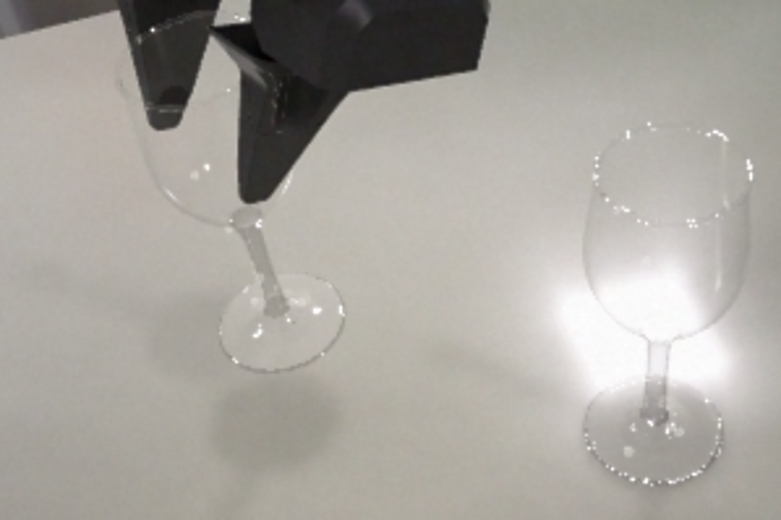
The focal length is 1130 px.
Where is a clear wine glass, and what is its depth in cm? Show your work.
Pixel: (283, 325)
Opposite edges: (171, 18), (288, 370)
Apparent size = √((288 - 171)² + (370 - 18)²) = 371 px
Physical size ≈ 15.1 cm
Depth = focal length · physical size / apparent size = 1130 · 15.1 / 371 = 46.0 cm
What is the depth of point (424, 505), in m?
0.45
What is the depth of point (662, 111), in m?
0.61
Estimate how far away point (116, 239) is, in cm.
58.4
